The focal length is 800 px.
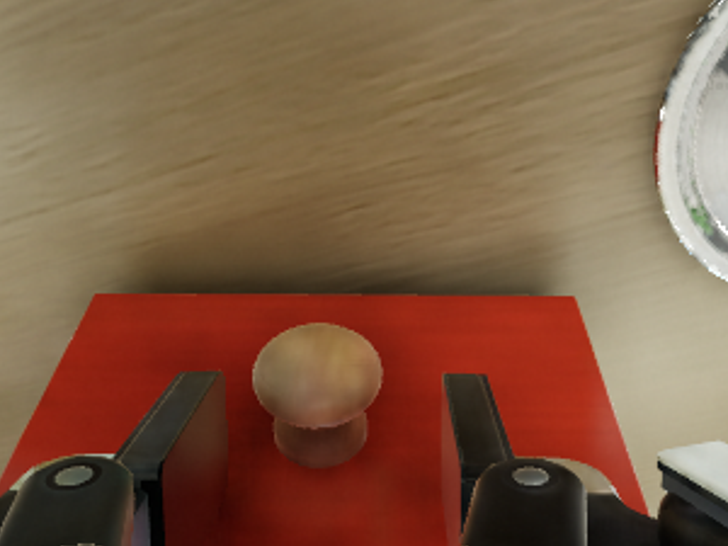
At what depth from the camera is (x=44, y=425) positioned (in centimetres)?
15.4

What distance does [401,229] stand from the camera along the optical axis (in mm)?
189

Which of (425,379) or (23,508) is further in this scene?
(425,379)

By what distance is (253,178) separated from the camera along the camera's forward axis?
0.182 m

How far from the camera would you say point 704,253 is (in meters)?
0.188

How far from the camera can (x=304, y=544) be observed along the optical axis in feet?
0.429

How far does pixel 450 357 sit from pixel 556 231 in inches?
1.74

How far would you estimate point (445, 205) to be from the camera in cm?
18.5

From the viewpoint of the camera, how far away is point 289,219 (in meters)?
0.188

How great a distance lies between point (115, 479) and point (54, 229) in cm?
11.7

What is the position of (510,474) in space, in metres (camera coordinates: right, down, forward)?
(0.016, 0.023, 0.089)

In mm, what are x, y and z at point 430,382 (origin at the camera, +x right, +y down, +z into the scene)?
(14, 22, 163)

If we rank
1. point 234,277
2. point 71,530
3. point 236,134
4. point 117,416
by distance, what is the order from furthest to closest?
point 234,277, point 236,134, point 117,416, point 71,530

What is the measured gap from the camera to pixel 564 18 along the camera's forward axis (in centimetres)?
16.0

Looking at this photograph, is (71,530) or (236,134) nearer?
(71,530)

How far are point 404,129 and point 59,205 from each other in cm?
8.2

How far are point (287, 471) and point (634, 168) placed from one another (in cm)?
10.2

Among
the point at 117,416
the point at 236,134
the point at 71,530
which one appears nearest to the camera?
the point at 71,530

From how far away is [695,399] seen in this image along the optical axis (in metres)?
0.219

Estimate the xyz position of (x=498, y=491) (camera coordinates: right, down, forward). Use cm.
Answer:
(1.4, 2.3, 8.5)

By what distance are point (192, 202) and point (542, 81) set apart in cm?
8.4

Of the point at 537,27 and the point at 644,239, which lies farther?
the point at 644,239

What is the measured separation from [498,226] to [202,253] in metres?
0.072
